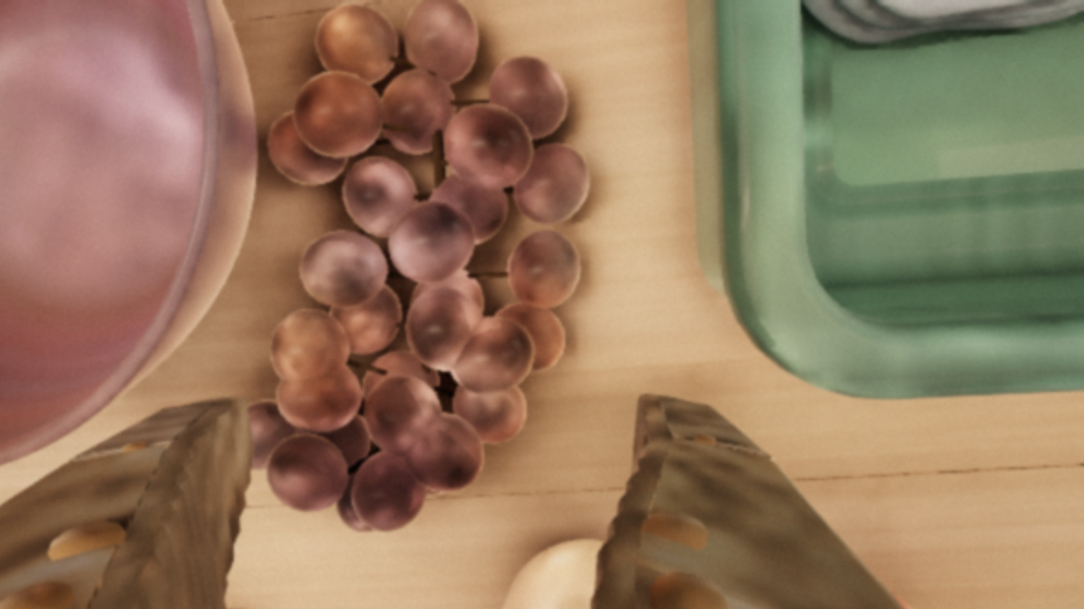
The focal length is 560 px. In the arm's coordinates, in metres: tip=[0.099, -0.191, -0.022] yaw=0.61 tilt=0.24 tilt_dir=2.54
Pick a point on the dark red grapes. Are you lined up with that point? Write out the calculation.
Dark red grapes: at (321, 442)
Going straight down, the gripper lands at: (465, 389)
Error right in the picture ~ -0.039 m
Error up in the picture ~ -0.013 m
Picture right, in the arm's axes = (cos(yaw), sin(yaw)) = (cos(0.61), sin(0.61)) = (0.820, 0.573)
Picture up, in the arm's axes = (-sin(yaw), cos(yaw)) = (-0.573, 0.820)
Move = error right * picture right + error up * picture up = -0.039 * (0.820, 0.573) + (-0.013) * (-0.573, 0.820) = (-0.025, -0.033) m
Goal = tip + move = (0.099, -0.191) + (-0.025, -0.033) = (0.074, -0.224) m
Length of the move = sqrt((-0.025)**2 + (-0.033)**2) = 0.041 m
Lined up (within 0.02 m)? 0.041 >= 0.02, so no
